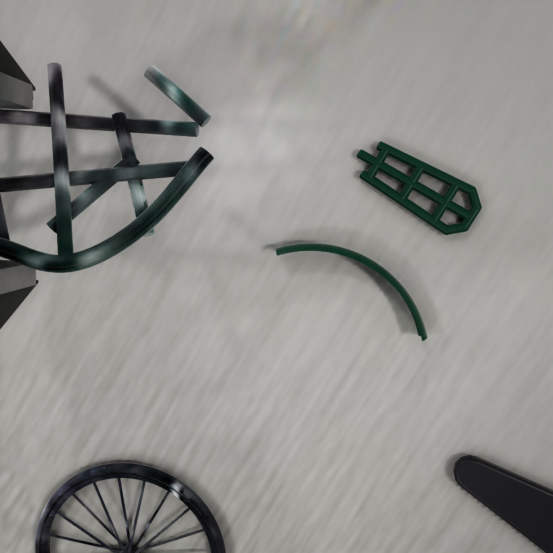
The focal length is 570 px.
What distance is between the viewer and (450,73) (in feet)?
0.572

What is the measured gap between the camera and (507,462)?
187 millimetres

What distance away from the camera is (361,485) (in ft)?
0.632

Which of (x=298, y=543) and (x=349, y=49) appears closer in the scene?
(x=349, y=49)

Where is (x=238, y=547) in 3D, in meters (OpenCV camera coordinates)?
(-0.013, 0.094, 0.200)

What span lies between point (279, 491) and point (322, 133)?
0.395 ft

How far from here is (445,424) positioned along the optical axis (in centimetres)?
18.7

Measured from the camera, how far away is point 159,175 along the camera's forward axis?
0.140 meters

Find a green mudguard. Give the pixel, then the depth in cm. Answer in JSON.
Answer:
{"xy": [416, 316], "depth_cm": 17.6}

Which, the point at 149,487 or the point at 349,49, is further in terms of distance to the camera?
the point at 149,487

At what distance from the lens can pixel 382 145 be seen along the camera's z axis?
17.5 cm

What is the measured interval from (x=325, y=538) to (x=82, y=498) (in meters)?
0.086

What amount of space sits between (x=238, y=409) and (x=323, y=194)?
77mm

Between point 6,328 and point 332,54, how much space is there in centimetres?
14.2

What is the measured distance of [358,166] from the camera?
0.592 feet

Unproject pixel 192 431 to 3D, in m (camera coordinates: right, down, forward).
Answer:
(-0.029, 0.053, 0.196)

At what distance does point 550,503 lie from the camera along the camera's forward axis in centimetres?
18.2
